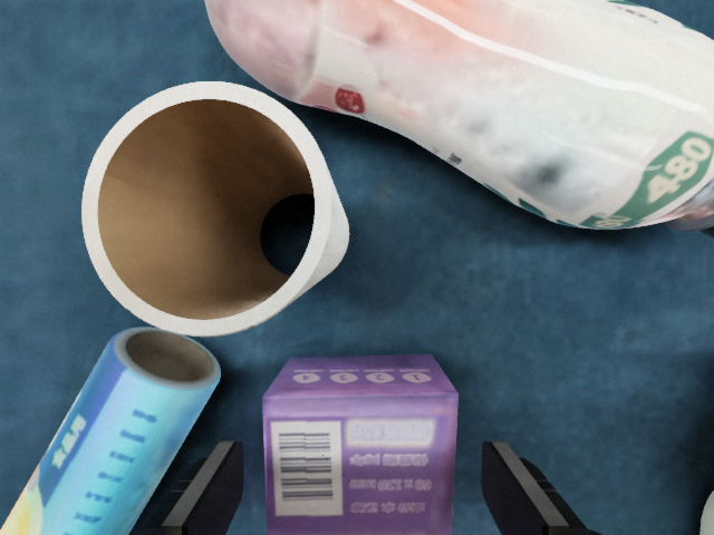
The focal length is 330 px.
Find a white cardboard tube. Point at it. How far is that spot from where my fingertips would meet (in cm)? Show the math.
Where the fingertips would meet: pixel (362, 454), depth ≈ 12.2 cm
White cardboard tube: pixel (225, 161), depth ≈ 8.9 cm
Forward = object depth - fingertip depth = 8.9 - 12.2 = -3.3 cm
Right of the fingertips ≈ -3.8 cm
Down from the fingertips ≈ -9.9 cm
Distance = sqrt(forward^2 + right^2 + down^2) = sqrt((-3.3)^2 + (-3.8)^2 + (-9.9)^2) = 11.1 cm
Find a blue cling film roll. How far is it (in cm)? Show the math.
Pixel: (83, 489)
Edge pixels: (64, 418), (163, 475)
Size in the image = sqrt((163 - 64)^2 + (475 - 418)^2) = 114 px
Actual size ≈ 4.4 cm
Distance = focal length * actual size / size in the image = 330 * 4.4 / 114 = 12.7 cm
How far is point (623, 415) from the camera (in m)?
0.16
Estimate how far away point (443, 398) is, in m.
0.12
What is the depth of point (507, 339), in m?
0.16
